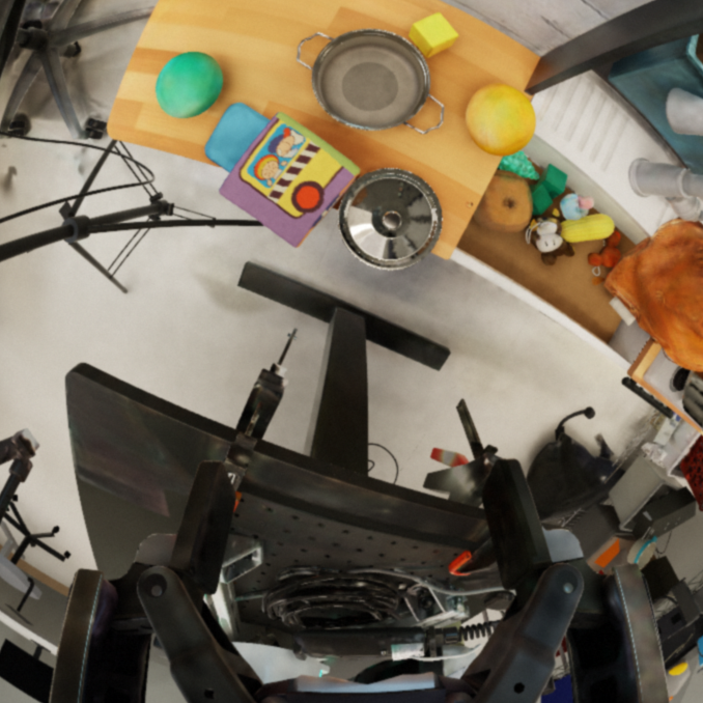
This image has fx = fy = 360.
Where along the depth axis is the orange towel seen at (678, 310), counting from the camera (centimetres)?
27.0

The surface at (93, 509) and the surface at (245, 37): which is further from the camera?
surface at (93, 509)

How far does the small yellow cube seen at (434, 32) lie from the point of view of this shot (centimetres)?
21.9

